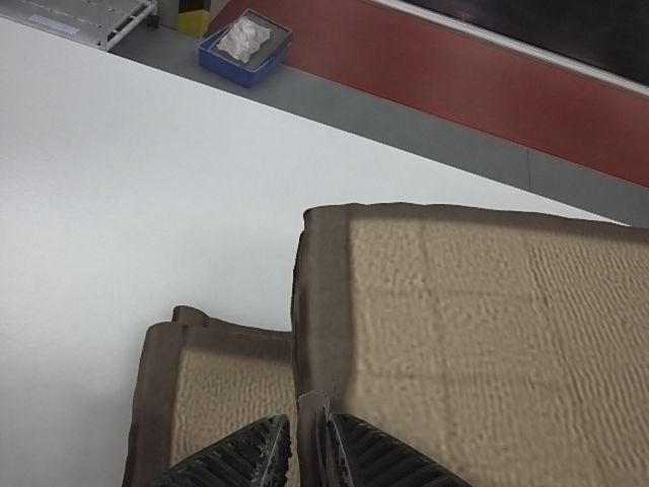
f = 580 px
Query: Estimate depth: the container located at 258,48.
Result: It's about 75.5 inches away.
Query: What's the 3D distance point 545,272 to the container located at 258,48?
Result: ~73.7 inches
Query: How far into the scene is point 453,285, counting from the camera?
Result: That's 7.0 inches.
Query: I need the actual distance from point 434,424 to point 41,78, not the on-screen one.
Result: It's about 14.3 inches.
